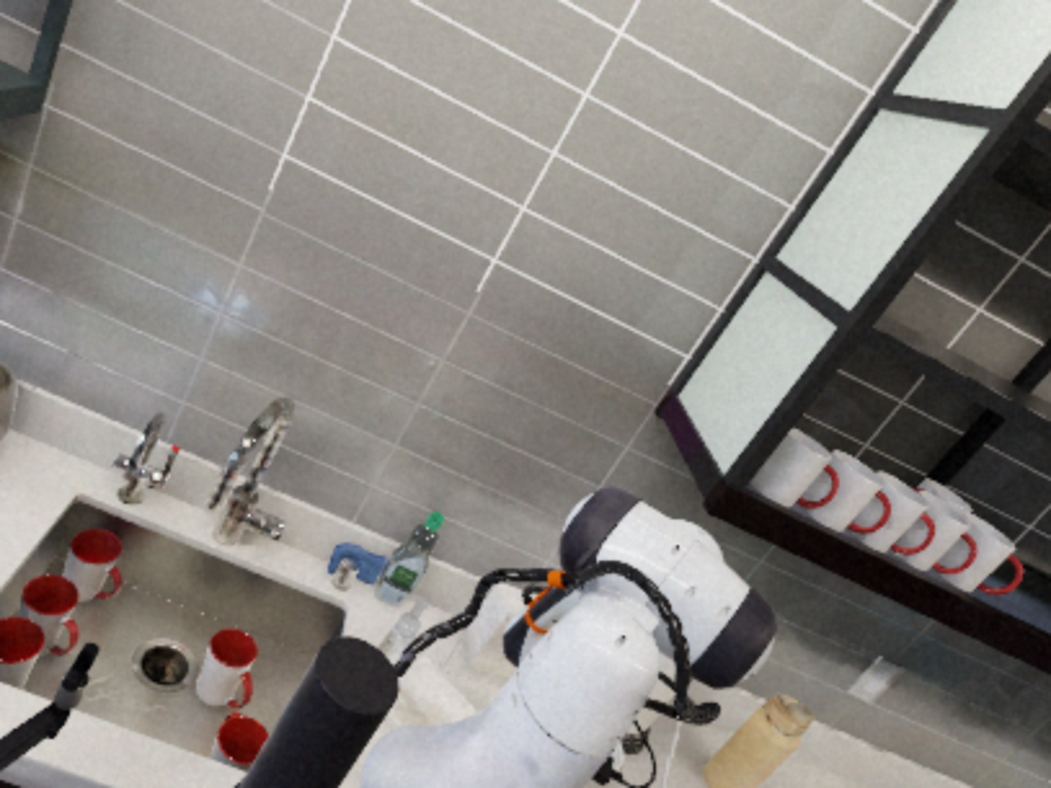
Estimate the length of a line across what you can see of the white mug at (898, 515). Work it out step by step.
Physical size: about 11.8 cm
Endpoints: (878, 552), (913, 491)
Apparent size = sqrt((913 - 878)^2 + (552 - 491)^2) = 70 px
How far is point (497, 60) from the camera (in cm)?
119.8
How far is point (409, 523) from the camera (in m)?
1.536
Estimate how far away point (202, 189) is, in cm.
128.9
